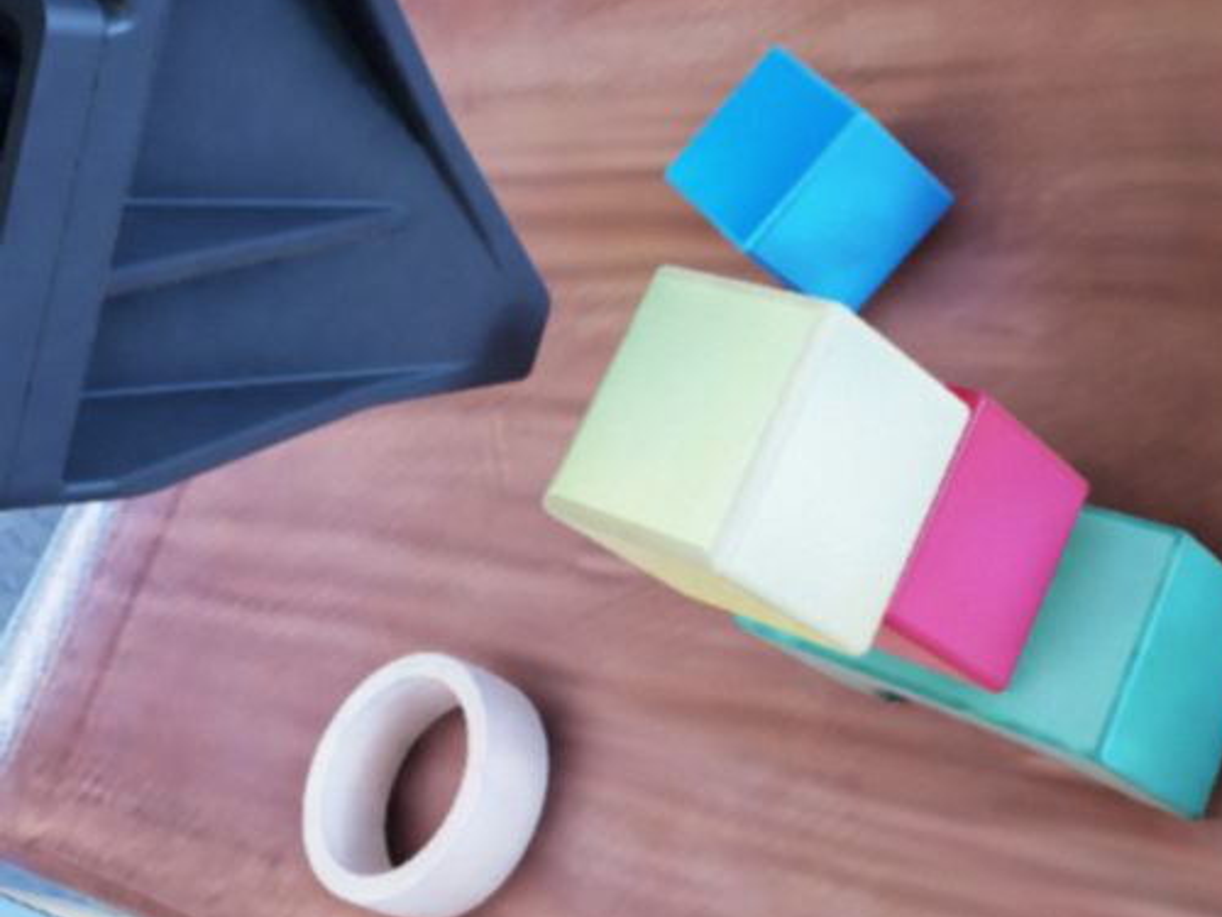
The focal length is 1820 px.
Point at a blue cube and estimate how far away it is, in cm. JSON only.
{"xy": [749, 160], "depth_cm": 29.8}
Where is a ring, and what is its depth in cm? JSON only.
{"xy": [514, 781], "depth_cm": 29.2}
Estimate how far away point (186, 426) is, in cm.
18.8
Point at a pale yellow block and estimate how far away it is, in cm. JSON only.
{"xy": [756, 434], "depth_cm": 18.6}
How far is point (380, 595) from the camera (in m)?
0.345
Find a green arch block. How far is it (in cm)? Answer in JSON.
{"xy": [1164, 678], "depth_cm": 22.0}
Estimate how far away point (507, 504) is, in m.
0.337
